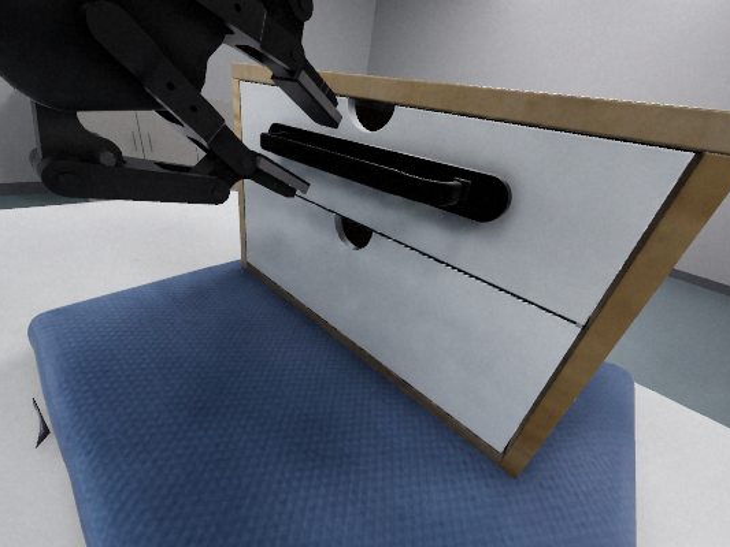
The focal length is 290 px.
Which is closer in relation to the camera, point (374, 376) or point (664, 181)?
point (664, 181)

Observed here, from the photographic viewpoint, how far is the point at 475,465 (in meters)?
0.192

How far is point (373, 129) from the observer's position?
1.327 feet

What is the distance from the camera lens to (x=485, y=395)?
0.186m

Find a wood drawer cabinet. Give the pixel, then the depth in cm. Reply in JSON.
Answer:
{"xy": [584, 214], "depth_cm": 12.8}

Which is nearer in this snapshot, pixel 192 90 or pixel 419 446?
pixel 192 90

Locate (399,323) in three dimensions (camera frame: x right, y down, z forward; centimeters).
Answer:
(2.6, 3.8, 21.9)

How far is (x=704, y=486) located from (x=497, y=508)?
0.225 metres

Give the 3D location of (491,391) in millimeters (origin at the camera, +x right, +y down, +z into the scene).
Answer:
(80, 75, 183)

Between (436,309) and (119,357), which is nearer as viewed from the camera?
(436,309)

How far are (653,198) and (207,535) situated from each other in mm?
247

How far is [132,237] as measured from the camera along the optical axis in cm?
47.1

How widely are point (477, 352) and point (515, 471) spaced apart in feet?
0.272

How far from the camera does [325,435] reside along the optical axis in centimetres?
19.4

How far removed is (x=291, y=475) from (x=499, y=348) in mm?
143

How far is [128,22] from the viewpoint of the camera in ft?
0.286

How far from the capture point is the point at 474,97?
5.69 inches

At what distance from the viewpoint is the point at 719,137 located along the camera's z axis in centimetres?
9.7
